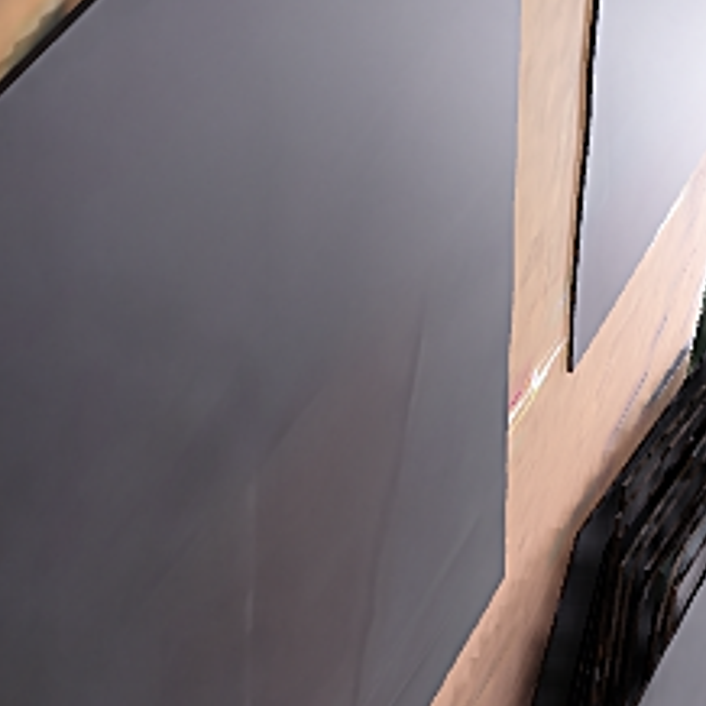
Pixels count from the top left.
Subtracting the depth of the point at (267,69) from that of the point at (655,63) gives 14.8 cm.
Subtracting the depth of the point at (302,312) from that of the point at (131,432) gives -3.0 cm.
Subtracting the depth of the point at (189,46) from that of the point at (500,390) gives 15.2 cm.
